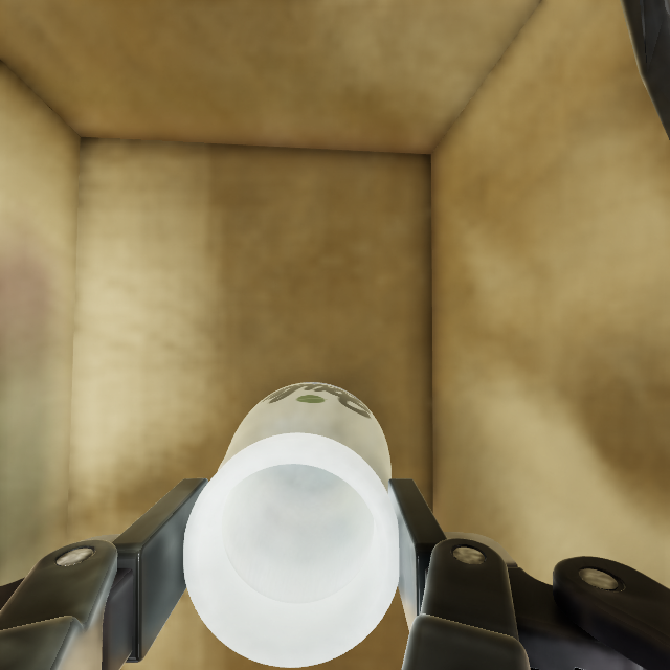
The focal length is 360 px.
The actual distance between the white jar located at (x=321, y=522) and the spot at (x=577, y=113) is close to 18 cm.
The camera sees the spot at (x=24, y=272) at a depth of 16 cm.
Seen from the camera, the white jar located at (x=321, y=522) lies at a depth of 16 cm.
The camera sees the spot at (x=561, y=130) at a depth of 11 cm.
